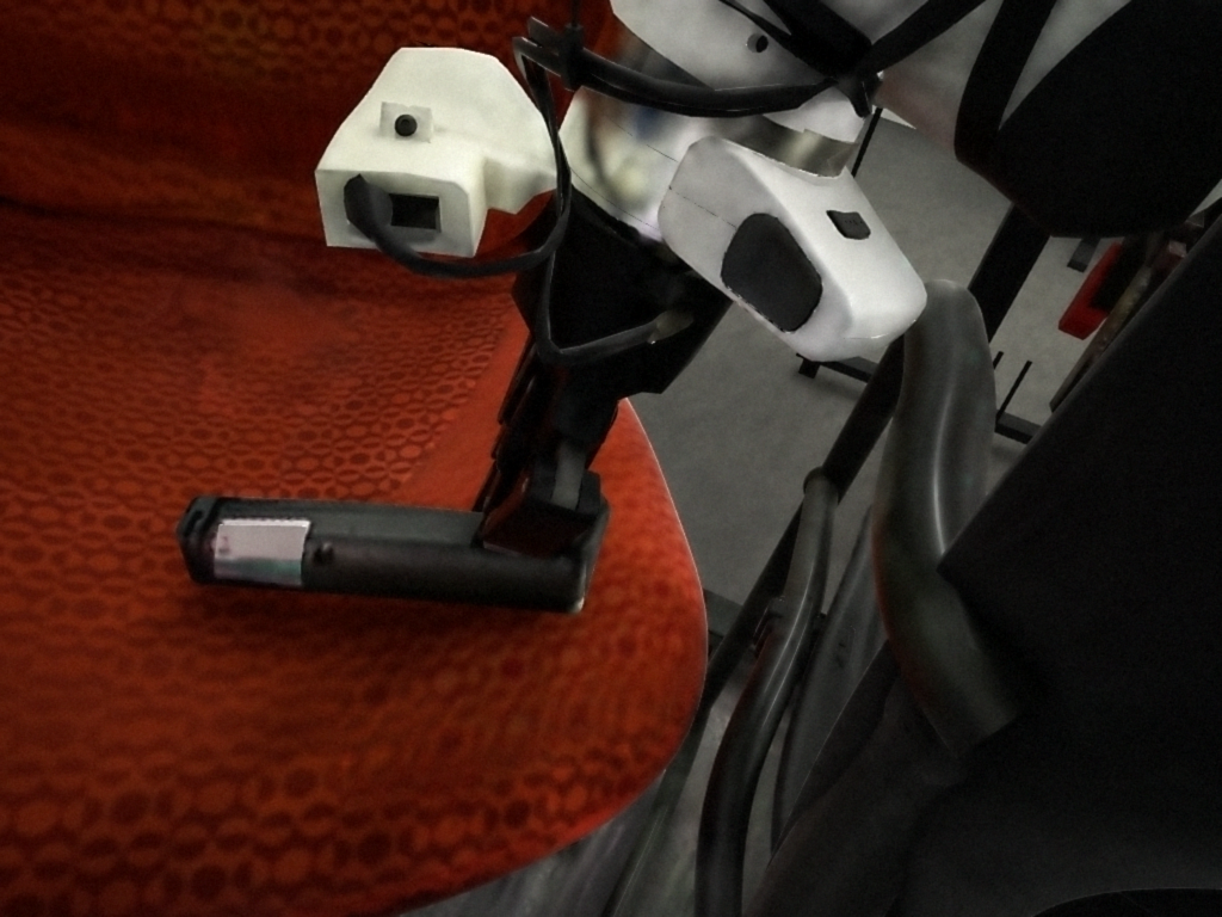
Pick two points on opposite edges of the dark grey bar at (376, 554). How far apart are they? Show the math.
Physical span ≈ 18.2 cm
Opposite edges: (182, 556), (598, 553)
Apparent span = √((598 - 182)² + (556 - 553)²) = 416 px
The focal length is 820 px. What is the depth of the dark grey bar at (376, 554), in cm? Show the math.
Distance = focal length · physical span / apparent span = 820 · 18.2 / 416 = 35.9 cm
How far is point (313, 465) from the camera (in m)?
0.488
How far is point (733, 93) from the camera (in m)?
0.206
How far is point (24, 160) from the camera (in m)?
0.529
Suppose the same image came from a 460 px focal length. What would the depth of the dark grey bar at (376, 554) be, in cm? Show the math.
Distance = focal length · physical span / apparent span = 460 · 18.2 / 416 = 20.1 cm
